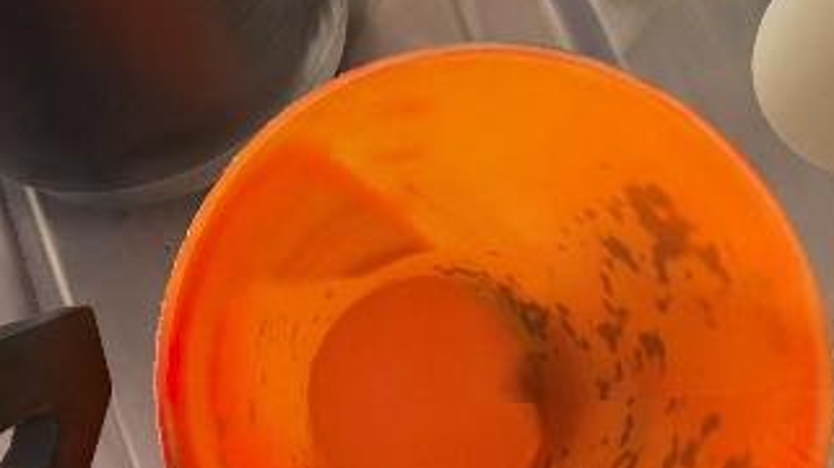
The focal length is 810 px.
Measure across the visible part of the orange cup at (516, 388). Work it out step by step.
Physical size ~ 8.2 cm
Endpoints: (156, 388), (833, 388)
Size in pixels = 833 - 156 = 677 px
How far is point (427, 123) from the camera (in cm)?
12.0
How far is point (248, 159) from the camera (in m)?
0.096
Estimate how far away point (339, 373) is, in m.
0.204
